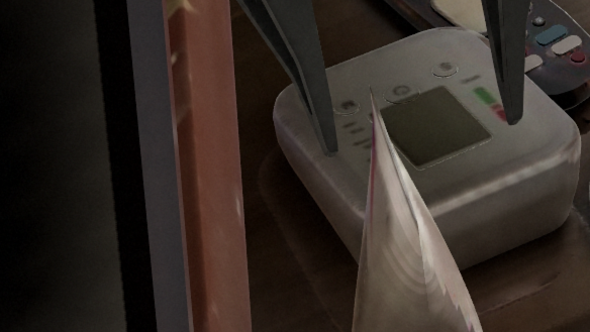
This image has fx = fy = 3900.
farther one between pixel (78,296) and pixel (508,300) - Pixel (508,300).
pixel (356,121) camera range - 1.50 m.
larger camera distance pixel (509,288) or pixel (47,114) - Pixel (509,288).
